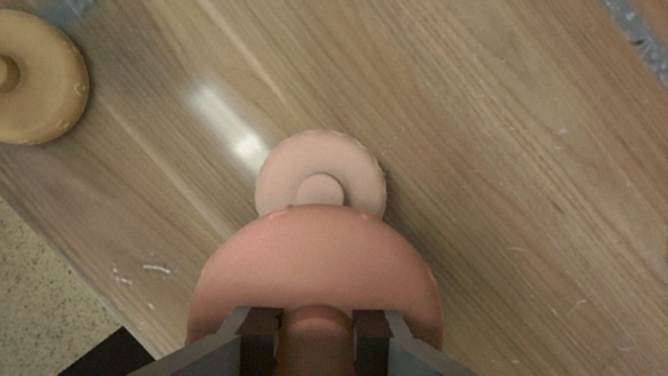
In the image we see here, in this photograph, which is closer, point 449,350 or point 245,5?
point 245,5

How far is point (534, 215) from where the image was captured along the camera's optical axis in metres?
0.217

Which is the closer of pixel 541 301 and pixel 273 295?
pixel 273 295

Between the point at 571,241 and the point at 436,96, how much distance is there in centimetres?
16.5

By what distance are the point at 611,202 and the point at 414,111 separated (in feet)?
0.591

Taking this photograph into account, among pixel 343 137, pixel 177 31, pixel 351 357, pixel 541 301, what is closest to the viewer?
pixel 351 357

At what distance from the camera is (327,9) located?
203 mm

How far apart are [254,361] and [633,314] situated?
12.71 inches

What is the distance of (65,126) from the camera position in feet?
0.637

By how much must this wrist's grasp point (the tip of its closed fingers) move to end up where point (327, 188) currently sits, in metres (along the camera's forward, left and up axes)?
(0.052, -0.002, 0.045)

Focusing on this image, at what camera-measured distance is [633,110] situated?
214 mm

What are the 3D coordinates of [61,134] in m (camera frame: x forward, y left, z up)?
(0.198, 0.205, 0.040)

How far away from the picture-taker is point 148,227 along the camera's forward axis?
209 mm

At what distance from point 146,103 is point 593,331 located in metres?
0.410

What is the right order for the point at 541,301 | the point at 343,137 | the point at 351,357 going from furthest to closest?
1. the point at 541,301
2. the point at 343,137
3. the point at 351,357

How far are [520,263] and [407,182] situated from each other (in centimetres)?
11.7

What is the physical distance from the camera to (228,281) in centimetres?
8.1

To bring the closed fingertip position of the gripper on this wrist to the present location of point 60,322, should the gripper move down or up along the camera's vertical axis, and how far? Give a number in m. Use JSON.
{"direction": "down", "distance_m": 0.505}

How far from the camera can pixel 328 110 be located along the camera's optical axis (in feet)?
0.682

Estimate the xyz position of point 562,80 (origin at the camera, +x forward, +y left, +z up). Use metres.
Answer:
(0.211, -0.182, 0.085)

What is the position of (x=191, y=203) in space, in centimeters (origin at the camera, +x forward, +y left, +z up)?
(20.9, 11.3, -1.2)

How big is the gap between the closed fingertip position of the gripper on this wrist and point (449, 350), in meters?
0.194

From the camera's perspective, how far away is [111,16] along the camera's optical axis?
0.654ft

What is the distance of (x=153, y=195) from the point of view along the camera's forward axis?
0.208 meters

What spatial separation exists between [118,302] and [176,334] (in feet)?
0.174

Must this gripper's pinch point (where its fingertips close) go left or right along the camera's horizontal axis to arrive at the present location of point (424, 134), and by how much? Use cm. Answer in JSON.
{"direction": "right", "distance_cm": 7.7}

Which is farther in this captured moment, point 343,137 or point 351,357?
point 343,137
